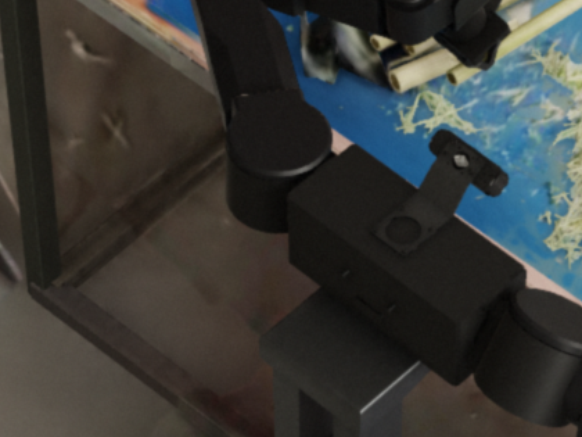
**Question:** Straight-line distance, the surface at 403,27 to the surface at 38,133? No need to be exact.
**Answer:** 0.9 m

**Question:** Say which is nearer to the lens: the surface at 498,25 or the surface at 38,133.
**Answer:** the surface at 498,25

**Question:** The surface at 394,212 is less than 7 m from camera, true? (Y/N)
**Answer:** Y

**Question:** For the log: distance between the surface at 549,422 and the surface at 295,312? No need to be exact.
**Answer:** 0.3 m

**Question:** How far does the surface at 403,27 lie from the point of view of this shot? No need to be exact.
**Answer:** 4.3 m

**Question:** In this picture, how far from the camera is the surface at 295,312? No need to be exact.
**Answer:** 4.1 m

